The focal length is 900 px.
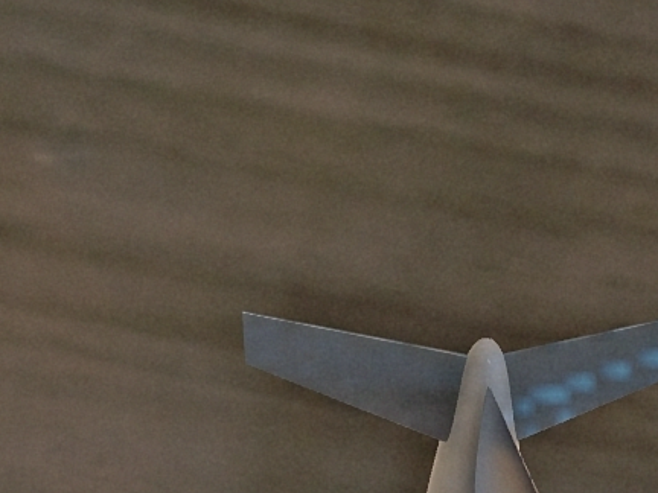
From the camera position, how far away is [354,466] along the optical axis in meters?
0.124

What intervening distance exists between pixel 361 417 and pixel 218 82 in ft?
0.156

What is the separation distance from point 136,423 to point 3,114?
1.69 inches

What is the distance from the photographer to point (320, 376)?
0.094 metres

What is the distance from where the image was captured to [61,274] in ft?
0.377

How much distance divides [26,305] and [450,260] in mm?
53

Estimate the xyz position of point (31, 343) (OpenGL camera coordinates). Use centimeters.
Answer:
(-3.8, -1.2, -11.8)

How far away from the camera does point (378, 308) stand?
11.5cm

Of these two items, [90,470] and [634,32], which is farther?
[90,470]

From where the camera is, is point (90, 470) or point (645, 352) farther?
point (90, 470)

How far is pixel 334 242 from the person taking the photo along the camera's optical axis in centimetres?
11.2

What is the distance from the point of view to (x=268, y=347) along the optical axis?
92mm

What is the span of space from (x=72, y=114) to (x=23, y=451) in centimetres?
4.7

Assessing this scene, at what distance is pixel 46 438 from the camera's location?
12.3cm

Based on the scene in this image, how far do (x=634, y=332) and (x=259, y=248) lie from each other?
0.046 metres

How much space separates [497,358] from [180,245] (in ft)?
0.141

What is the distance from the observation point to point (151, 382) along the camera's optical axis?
0.393 feet

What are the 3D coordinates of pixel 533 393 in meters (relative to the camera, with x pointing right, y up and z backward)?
(0.022, -0.016, -0.094)

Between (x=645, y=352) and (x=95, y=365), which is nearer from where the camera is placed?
(x=645, y=352)

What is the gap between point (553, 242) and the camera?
0.111m

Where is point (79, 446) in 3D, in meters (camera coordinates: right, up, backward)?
(-0.033, -0.027, -0.124)
